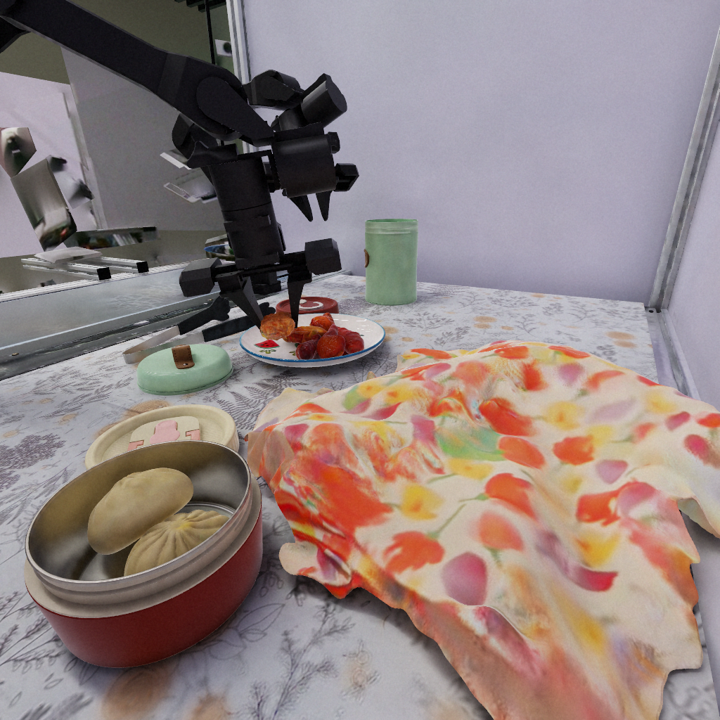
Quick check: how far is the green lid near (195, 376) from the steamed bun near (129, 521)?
They're about 26 cm apart.
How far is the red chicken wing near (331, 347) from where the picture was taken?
51 cm.
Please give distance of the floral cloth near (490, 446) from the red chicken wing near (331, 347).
They're about 25 cm apart.
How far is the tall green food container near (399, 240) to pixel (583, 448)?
It comes to 54 cm.
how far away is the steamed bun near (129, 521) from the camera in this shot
It's about 22 cm away.
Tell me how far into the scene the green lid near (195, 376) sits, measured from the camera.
Looks like 47 cm.
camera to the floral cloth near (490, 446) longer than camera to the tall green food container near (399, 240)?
no
